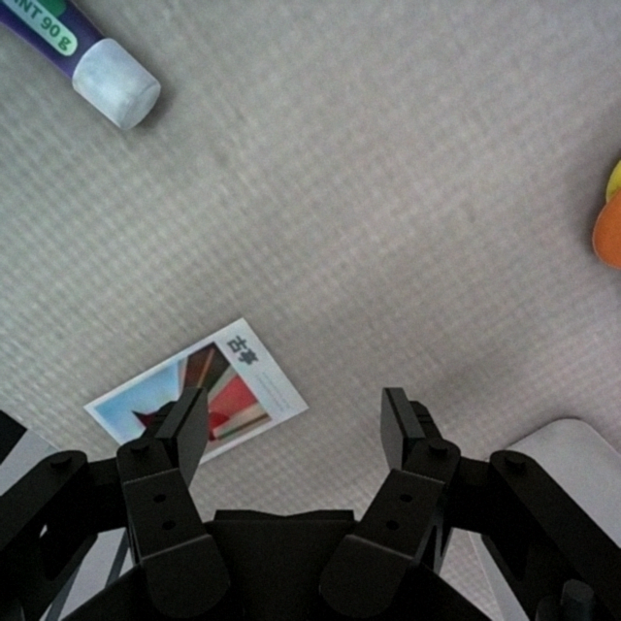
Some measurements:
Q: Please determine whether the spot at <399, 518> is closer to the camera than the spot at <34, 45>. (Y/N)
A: Y
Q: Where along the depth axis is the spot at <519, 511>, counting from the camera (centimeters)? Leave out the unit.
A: 10
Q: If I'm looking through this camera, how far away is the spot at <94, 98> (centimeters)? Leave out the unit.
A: 24
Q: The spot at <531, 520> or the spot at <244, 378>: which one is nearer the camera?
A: spot at <531, 520>
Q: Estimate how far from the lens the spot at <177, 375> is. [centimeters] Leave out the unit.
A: 34
